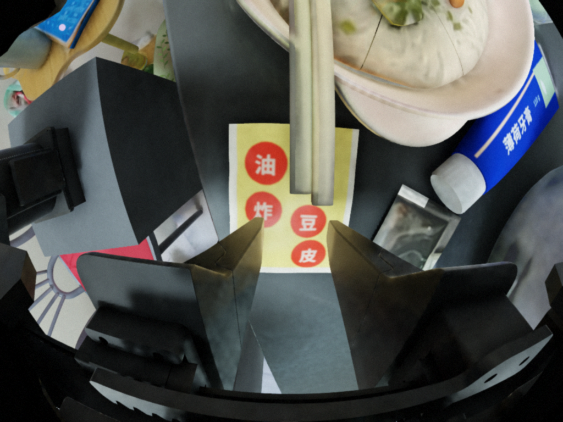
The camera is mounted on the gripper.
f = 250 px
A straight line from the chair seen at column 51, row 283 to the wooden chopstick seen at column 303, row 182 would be 83.7 cm long.
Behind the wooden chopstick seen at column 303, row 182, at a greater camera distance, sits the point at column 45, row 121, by 4.8 cm.
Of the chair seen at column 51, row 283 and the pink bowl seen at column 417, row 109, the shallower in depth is the pink bowl.
